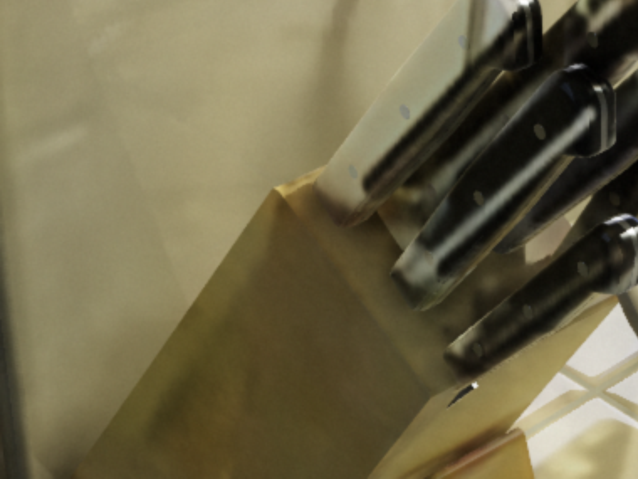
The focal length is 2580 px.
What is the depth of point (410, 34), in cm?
99.1
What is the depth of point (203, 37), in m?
0.913
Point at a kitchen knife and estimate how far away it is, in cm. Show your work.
Pixel: (481, 194)
Edges: (474, 159), (526, 212)
Span in pixels = sqrt((526 - 474)**2 + (212 - 159)**2) = 74 px
True span ~ 2.1 cm
Distance from the camera = focal length * true span / span in pixels = 2580 * 2.1 / 74 = 73.2 cm
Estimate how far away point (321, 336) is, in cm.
79.5
